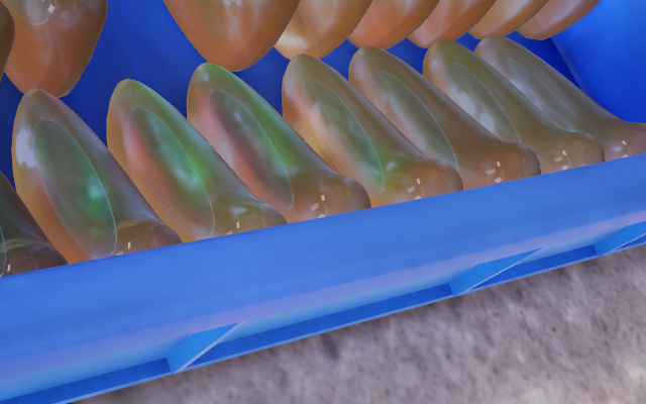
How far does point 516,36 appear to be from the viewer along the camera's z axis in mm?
437

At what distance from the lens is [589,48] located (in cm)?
43.3

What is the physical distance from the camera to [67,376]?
267mm

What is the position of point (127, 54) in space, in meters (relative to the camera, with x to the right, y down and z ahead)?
(-0.070, -0.053, 0.345)

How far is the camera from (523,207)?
25.2cm

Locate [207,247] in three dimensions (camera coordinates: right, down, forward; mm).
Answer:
(-25, 10, 209)

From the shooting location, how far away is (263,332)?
30.8cm

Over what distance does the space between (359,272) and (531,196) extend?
2.37 inches

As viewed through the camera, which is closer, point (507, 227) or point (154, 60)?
point (507, 227)

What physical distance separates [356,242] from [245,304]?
1.28 inches

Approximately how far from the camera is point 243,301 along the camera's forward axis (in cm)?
20.7

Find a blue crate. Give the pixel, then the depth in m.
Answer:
(501, 241), 0.245 m

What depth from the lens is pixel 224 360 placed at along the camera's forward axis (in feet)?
0.992

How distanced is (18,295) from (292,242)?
0.061 meters

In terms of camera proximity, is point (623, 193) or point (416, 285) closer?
point (623, 193)

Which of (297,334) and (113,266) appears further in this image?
(297,334)

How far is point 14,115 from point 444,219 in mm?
155

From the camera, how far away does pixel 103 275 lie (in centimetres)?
19.6
